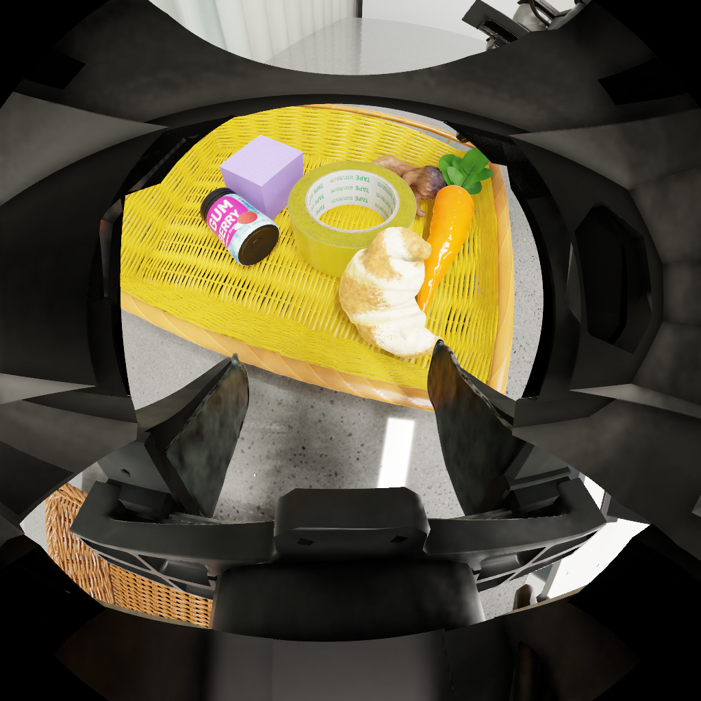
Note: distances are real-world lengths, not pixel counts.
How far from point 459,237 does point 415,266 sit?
0.292 ft

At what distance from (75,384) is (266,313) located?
0.239 metres

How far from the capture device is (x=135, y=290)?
0.647 feet

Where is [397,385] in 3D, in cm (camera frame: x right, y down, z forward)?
(2.8, 2.1, 17.5)

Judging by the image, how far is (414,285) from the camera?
7.24 inches

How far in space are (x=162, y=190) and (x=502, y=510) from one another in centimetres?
36.9

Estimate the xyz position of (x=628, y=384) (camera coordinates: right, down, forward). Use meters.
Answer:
(0.019, 0.002, 0.013)

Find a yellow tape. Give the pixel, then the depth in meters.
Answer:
(330, 188), 0.246 meters

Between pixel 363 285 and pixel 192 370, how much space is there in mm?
165

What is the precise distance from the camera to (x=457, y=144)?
32.3cm

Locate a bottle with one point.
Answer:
(255,228)

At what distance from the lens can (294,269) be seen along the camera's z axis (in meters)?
0.255

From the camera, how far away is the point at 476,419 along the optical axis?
9.1cm

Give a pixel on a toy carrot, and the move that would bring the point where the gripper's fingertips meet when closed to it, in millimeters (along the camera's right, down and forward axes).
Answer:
[462, 184], offset (118, -178, 120)

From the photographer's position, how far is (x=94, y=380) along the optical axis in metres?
0.012

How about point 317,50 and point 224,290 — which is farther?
point 317,50

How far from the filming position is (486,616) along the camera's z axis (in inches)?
6.71

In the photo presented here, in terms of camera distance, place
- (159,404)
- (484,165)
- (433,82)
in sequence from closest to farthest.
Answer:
1. (433,82)
2. (159,404)
3. (484,165)

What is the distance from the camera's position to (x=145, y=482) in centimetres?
5.8

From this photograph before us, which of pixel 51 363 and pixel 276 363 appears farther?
pixel 276 363
